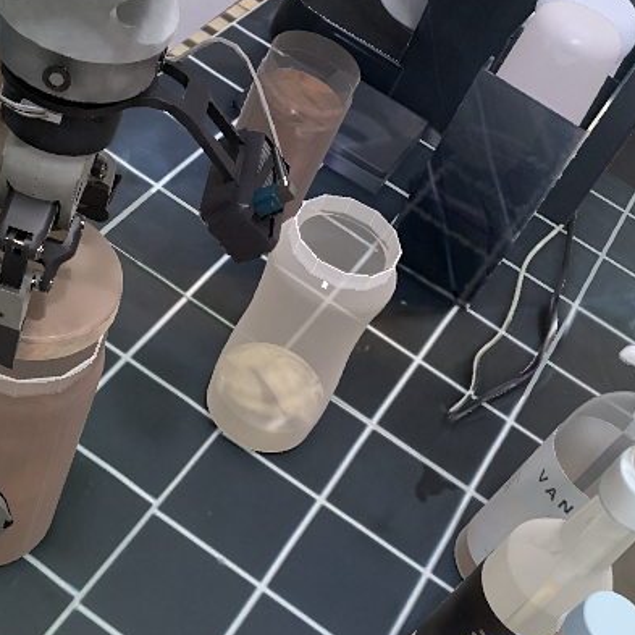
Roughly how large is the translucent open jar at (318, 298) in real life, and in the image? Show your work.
Physical span: about 21.4 cm
Edge pixels: (248, 447), (363, 204)
Span in pixels = sqrt((363 - 248)^2 + (447 - 204)^2) = 269 px
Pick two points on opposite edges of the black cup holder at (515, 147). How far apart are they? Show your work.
Physical span: about 10.4 cm
Edge pixels: (458, 108), (558, 177)
Span in pixels = sqrt((558 - 458)^2 + (177 - 108)^2) = 121 px
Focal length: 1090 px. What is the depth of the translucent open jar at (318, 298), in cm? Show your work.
Depth = focal length * physical span / span in pixels = 1090 * 21.4 / 269 = 86.7 cm
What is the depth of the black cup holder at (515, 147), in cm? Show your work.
Depth = focal length * physical span / span in pixels = 1090 * 10.4 / 121 = 93.7 cm
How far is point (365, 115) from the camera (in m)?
1.16
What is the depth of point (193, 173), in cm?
106.6
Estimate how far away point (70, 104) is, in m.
0.48
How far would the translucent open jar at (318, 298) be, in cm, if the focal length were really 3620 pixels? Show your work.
Depth = focal length * physical span / span in pixels = 3620 * 21.4 / 269 = 288.0 cm
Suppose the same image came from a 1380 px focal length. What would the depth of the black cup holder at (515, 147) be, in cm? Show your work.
Depth = focal length * physical span / span in pixels = 1380 * 10.4 / 121 = 118.6 cm
